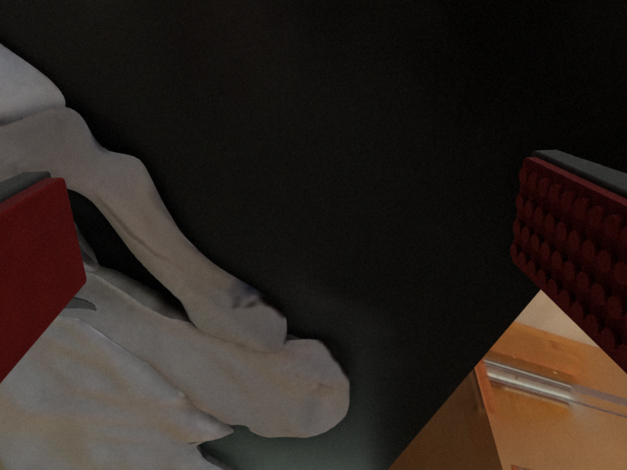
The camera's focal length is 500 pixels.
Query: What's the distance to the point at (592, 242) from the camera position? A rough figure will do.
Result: 7 cm
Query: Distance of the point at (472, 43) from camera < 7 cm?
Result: no
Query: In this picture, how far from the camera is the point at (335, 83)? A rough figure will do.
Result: 13 cm
